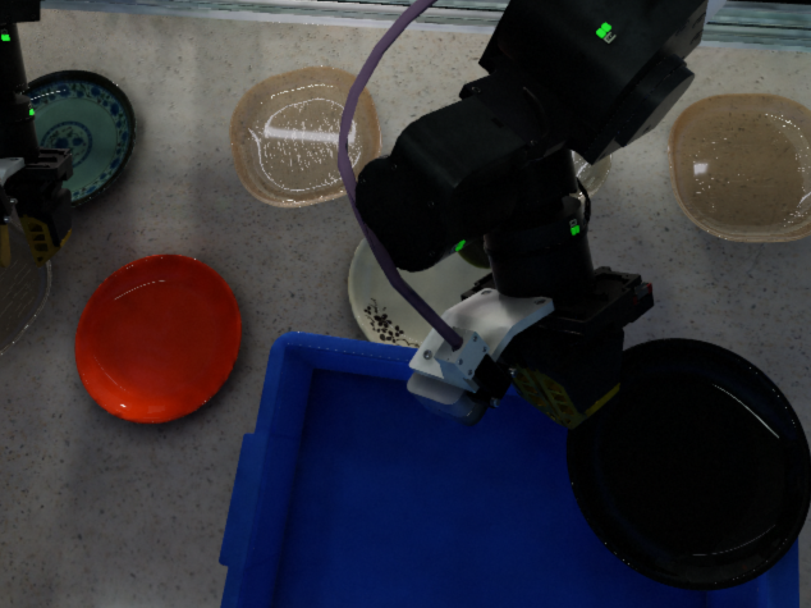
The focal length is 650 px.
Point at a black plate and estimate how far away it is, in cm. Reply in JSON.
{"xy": [677, 490], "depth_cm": 41.4}
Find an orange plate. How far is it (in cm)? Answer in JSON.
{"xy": [181, 343], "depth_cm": 58.7}
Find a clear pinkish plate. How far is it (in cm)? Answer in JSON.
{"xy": [747, 184], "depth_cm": 58.6}
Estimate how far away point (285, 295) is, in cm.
59.6
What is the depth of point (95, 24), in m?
0.694
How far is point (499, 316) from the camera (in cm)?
34.9
